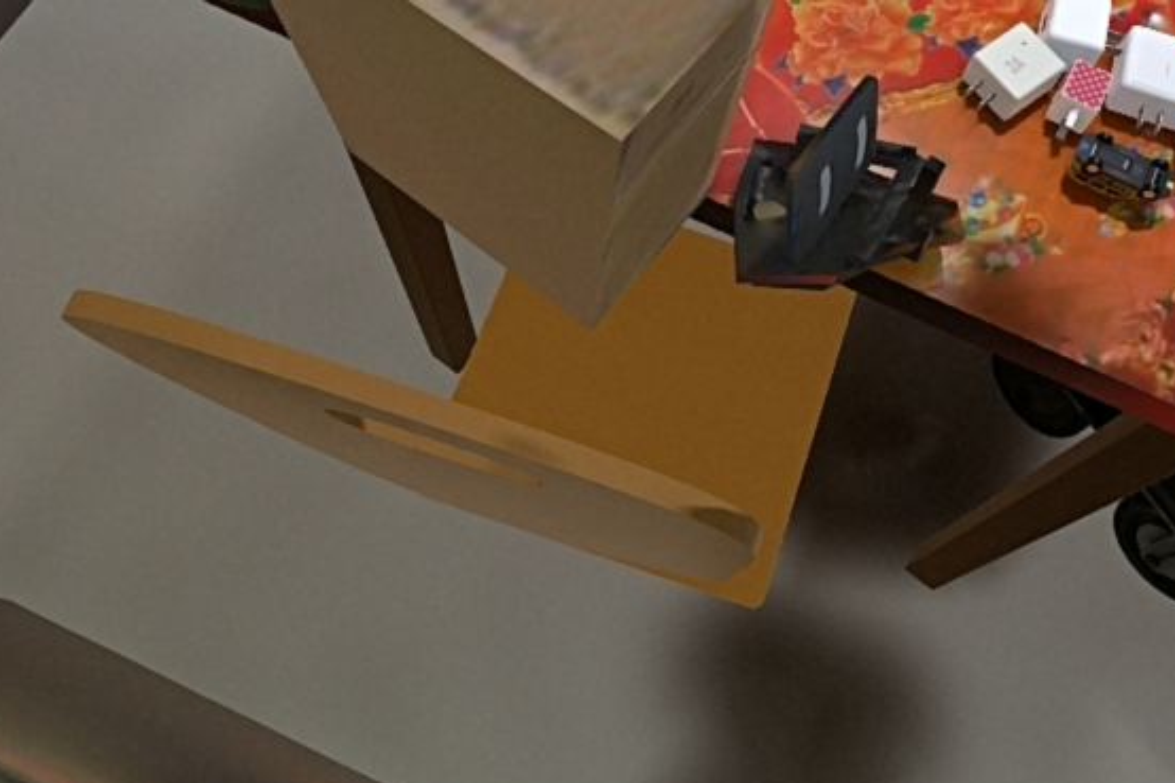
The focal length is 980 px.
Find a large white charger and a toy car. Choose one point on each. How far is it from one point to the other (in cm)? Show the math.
Large white charger: pixel (1165, 96), depth ≈ 65.5 cm
Toy car: pixel (1131, 170), depth ≈ 64.1 cm
Difference across the image ≈ 6.1 cm
Depth difference = 65.5 - 64.1 = 1.4 cm
Total distance = √(difference across the image² + depth difference²) = √(6.1² + 1.4²) = 6.3 cm
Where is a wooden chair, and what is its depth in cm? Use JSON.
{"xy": [611, 431], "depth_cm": 93.0}
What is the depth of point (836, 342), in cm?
98.1
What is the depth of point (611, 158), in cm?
41.7
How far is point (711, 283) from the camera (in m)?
0.985
